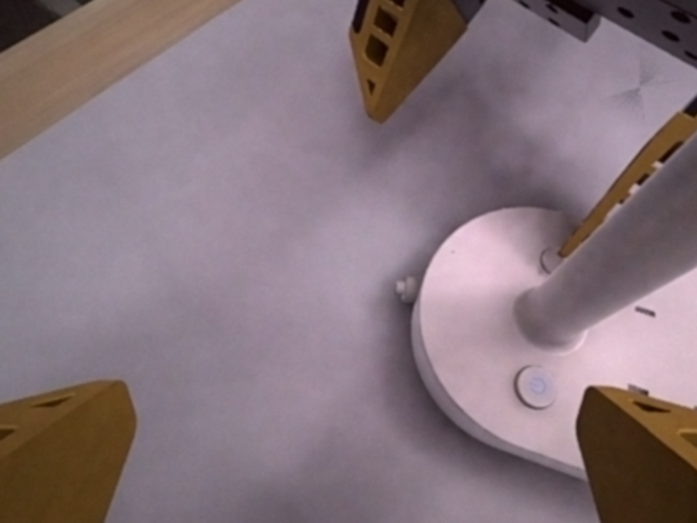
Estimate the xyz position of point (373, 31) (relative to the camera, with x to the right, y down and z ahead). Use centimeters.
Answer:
(1.0, -9.3, 17.5)

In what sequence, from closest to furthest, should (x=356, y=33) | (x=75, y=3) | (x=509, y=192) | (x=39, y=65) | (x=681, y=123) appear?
(x=681, y=123) → (x=356, y=33) → (x=509, y=192) → (x=39, y=65) → (x=75, y=3)

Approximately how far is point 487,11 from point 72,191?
26.2 cm

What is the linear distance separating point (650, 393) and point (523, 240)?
0.072 metres

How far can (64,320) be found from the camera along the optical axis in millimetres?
201

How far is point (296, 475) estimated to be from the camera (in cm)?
17.3

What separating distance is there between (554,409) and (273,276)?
12.9 centimetres

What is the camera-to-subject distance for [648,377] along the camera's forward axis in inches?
6.00

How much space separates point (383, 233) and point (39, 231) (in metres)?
0.162

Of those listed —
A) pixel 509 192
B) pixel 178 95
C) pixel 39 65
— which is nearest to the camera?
pixel 509 192

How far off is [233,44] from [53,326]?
18.0 cm

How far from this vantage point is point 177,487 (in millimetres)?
173

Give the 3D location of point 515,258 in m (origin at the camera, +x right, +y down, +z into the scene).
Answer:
(0.068, -0.001, 0.173)

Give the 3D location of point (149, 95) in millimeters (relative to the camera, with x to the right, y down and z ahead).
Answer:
(-109, -92, 250)

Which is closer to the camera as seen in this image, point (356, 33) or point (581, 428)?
point (581, 428)

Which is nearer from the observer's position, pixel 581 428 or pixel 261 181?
pixel 581 428

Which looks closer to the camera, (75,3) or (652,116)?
(652,116)

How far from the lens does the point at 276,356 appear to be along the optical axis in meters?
0.192

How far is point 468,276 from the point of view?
0.559ft

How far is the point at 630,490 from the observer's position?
73 millimetres

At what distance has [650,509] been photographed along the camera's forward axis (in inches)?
2.65

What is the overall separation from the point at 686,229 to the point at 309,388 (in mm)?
146

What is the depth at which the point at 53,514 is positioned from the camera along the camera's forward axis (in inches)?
2.91
